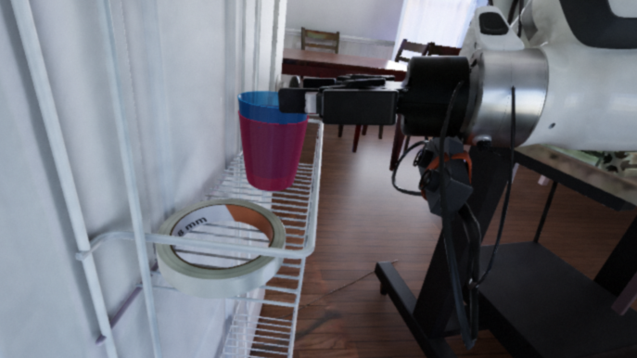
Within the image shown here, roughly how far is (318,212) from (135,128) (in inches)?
62.36

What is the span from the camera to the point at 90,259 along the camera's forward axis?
155 millimetres

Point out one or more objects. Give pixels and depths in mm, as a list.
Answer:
- tape roll [251, 272]: 212 mm
- pink cup [277, 156]: 319 mm

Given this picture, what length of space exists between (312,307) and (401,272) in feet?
1.549

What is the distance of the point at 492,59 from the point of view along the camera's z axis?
0.250 meters

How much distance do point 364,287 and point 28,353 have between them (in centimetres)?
125.0

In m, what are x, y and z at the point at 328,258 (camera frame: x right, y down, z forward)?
(0.048, 0.369, 1.416)

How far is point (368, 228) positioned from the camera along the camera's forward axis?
167.2 centimetres

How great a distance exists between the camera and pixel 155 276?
0.247 meters

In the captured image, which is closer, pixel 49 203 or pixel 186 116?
pixel 49 203

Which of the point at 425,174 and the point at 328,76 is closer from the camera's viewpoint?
the point at 425,174

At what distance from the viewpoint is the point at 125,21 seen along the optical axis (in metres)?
0.183

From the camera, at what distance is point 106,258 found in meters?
0.181

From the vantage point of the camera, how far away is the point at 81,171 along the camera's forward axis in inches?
5.98

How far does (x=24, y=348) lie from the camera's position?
0.437ft

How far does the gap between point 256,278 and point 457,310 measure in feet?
0.426

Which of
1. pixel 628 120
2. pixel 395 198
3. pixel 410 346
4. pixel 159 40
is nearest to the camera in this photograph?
pixel 159 40

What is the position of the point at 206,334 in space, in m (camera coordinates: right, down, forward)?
(-0.164, 0.227, 0.442)
